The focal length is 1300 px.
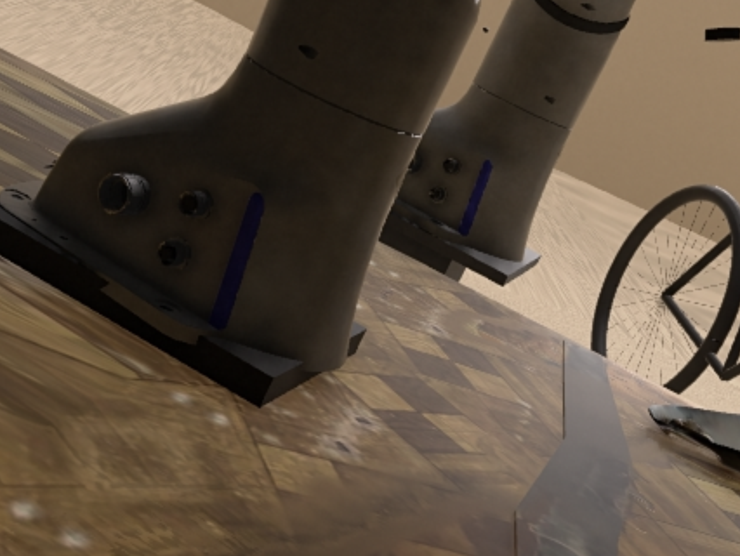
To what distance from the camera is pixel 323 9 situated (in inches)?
26.41

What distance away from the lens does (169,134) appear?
0.707 metres

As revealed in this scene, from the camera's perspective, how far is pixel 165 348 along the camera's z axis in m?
0.685

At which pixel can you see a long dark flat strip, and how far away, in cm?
[568, 548], 68.2 cm

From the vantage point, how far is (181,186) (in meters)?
0.697

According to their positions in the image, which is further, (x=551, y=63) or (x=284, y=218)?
(x=551, y=63)

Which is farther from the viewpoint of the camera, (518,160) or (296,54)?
(518,160)

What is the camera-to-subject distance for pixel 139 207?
0.701m

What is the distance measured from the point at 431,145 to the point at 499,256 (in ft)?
0.419

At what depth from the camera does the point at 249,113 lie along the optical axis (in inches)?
27.22

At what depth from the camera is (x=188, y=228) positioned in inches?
27.40

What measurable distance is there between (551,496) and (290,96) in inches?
10.57

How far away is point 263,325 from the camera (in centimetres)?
69.6

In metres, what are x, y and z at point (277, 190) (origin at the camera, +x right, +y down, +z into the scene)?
(-0.049, -0.046, 0.681)

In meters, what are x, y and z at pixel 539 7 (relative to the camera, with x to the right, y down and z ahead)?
(0.159, -0.254, 1.238)

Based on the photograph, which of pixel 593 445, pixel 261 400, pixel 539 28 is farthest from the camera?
pixel 539 28

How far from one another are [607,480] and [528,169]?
0.516 m

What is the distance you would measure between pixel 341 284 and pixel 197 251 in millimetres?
83
